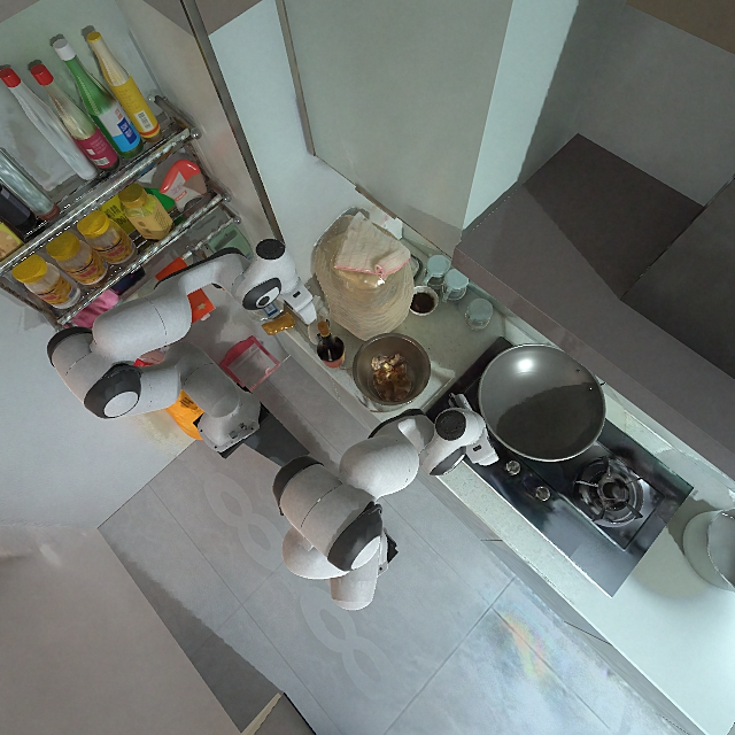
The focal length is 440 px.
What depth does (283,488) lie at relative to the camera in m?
0.754

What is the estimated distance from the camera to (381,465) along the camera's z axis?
2.497 feet

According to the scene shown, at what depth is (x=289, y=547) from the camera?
78.0cm

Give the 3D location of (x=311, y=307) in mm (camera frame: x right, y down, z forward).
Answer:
(-152, -165, 1209)

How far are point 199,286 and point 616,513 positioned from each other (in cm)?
135.9

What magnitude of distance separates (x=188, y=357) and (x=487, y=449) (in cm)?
80.7

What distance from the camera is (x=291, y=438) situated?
1.897 metres

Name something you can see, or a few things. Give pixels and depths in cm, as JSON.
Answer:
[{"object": "wok", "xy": [570, 408], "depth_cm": 132.1}, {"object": "red label bottle", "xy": [75, 122], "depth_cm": 90.7}, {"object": "metal wall rack", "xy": [47, 234], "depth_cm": 93.7}, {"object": "white red-capped bottle", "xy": [53, 131], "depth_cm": 90.0}, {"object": "yellow bottle", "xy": [148, 130], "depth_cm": 101.3}, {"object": "green glass bottle", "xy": [109, 115], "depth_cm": 93.5}]

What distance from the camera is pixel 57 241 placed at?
3.446 feet

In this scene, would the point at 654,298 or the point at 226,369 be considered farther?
the point at 226,369

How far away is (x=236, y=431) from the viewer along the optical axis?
1463 millimetres

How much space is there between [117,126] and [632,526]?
5.627ft

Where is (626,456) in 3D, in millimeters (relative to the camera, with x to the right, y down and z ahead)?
(825, 284, 1409)

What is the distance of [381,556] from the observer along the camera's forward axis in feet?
4.113

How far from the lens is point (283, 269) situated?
1080 mm

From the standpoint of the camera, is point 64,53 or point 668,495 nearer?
point 64,53

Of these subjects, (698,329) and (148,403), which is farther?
(148,403)

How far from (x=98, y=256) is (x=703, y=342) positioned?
1311 millimetres
